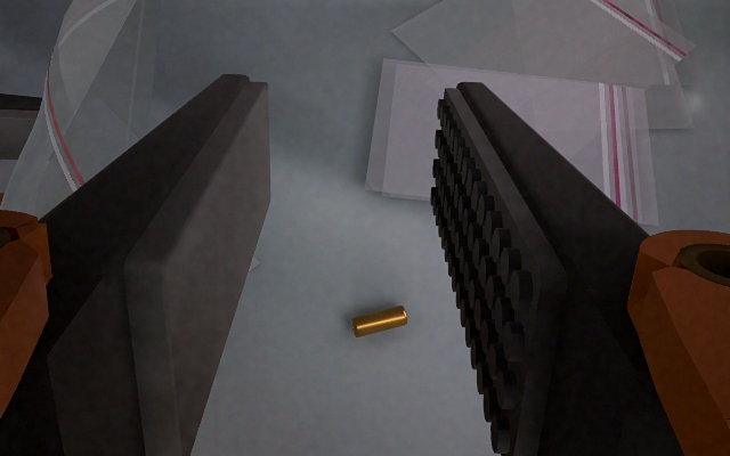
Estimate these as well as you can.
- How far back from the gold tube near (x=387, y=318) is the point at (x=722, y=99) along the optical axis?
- 6.2 cm
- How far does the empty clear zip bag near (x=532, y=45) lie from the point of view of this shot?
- 31.0 cm
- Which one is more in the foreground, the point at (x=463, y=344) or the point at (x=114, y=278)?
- the point at (x=114, y=278)
